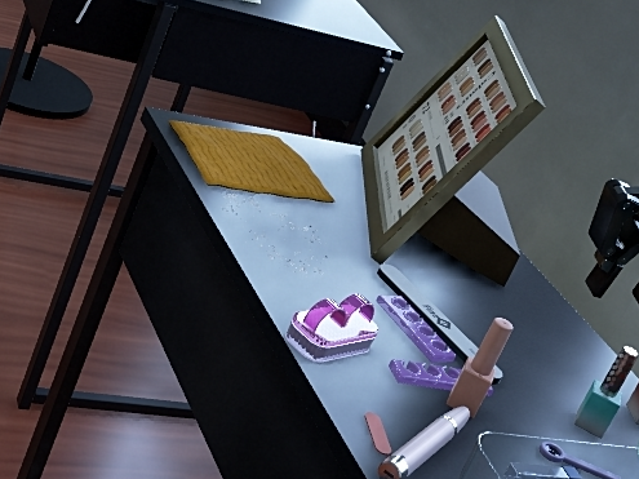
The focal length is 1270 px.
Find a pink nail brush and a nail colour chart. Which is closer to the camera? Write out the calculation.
Pink nail brush: at (340, 322), depth ≈ 106.1 cm
Nail colour chart: at (455, 112), depth ≈ 135.6 cm
Compare the depths: 106.1 < 135.6
Answer: pink nail brush
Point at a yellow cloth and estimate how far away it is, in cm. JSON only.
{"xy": [223, 165], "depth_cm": 130.3}
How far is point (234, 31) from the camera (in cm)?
185.1
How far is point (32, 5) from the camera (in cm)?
185.6
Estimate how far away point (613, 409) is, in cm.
109.6
